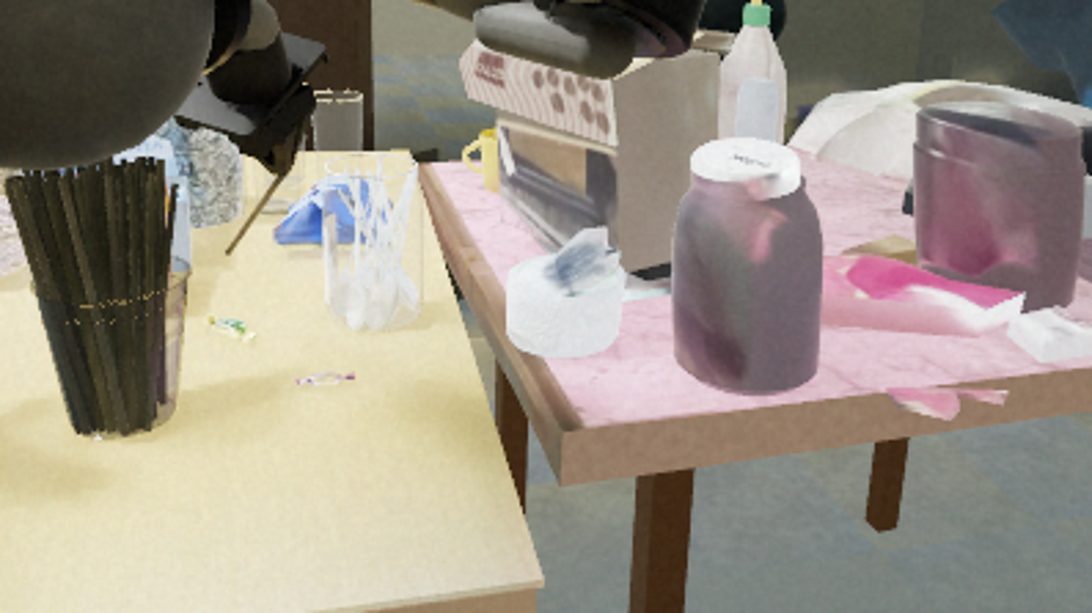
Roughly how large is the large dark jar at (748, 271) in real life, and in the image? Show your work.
Physical size: about 17.1 cm
Edge pixels: (748, 201), (748, 395)
Apparent size = 395 - 201 = 194 px
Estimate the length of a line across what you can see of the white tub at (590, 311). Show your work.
Physical size: about 11.0 cm
Edge pixels: (506, 301), (621, 315)
Apparent size = sqrt((621 - 506)^2 + (315 - 301)^2) = 116 px
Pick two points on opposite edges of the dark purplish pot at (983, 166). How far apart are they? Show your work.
Physical size: about 20.3 cm
Edge pixels: (999, 104), (999, 288)
Apparent size = 288 - 104 = 184 px
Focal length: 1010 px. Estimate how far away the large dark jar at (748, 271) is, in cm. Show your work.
Depth = focal length * physical size / apparent size = 1010 * 17.1 / 194 = 89.0 cm
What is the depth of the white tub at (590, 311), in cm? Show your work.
Depth = focal length * physical size / apparent size = 1010 * 11.0 / 116 = 95.8 cm
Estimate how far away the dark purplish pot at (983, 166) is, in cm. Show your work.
Depth = focal length * physical size / apparent size = 1010 * 20.3 / 184 = 111.4 cm
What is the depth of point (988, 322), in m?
1.037
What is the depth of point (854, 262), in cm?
108.8
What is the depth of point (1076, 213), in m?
1.073
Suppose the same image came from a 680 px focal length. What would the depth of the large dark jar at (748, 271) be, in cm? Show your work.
Depth = focal length * physical size / apparent size = 680 * 17.1 / 194 = 59.9 cm
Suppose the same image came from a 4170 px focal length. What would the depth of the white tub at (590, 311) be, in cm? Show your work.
Depth = focal length * physical size / apparent size = 4170 * 11.0 / 116 = 395.4 cm
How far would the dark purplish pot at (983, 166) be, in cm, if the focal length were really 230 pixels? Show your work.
Depth = focal length * physical size / apparent size = 230 * 20.3 / 184 = 25.4 cm
